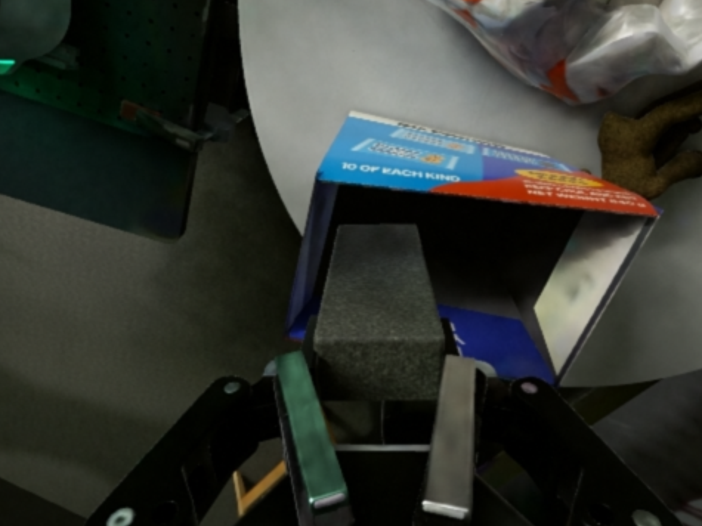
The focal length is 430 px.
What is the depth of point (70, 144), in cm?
59.4
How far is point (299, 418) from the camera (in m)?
0.119
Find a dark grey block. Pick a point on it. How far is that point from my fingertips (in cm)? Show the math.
Where the fingertips would meet: at (378, 332), depth ≈ 19.6 cm
Dark grey block: at (379, 346), depth ≈ 16.2 cm
Ahead = object depth - fingertip depth = 16.2 - 19.6 = -3.4 cm
Right of the fingertips ≈ 0.0 cm
Down from the fingertips ≈ 0.0 cm
Straight-line distance = sqrt(ahead^2 + right^2 + down^2) = sqrt((-3.4)^2 + 0.0^2 + 0.0^2) = 3.4 cm
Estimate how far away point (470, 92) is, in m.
0.482
